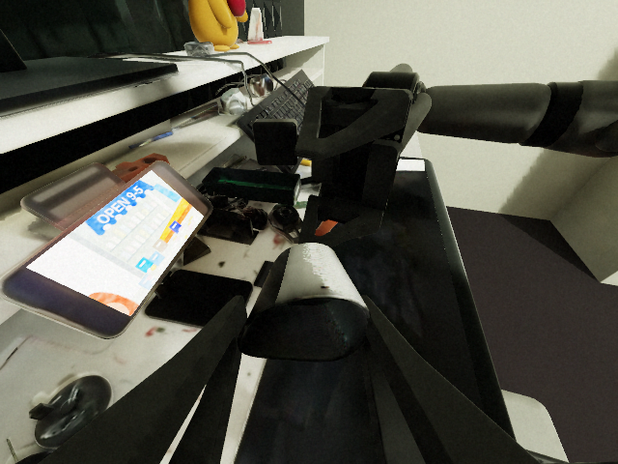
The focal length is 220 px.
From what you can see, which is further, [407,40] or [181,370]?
[407,40]

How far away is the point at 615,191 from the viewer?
1164 millimetres

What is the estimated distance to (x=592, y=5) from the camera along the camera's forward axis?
2.992ft

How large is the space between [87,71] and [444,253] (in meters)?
0.462

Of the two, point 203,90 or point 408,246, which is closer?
point 408,246

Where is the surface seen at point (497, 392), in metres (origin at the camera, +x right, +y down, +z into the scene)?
(0.181, 0.154, 0.214)

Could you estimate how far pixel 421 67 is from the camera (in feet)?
3.848

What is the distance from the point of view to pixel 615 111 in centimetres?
20.8

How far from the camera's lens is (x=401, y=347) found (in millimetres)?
60

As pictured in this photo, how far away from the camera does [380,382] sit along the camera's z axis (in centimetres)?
7.6

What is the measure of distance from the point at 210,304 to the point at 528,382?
3.971 ft

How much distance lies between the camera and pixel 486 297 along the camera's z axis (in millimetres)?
1106

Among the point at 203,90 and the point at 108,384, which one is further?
the point at 203,90

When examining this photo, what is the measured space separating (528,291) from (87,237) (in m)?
1.623

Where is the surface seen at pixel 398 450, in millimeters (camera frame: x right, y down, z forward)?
(26, 64, 66)

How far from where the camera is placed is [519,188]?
1.447 metres

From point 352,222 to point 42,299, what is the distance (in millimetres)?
210
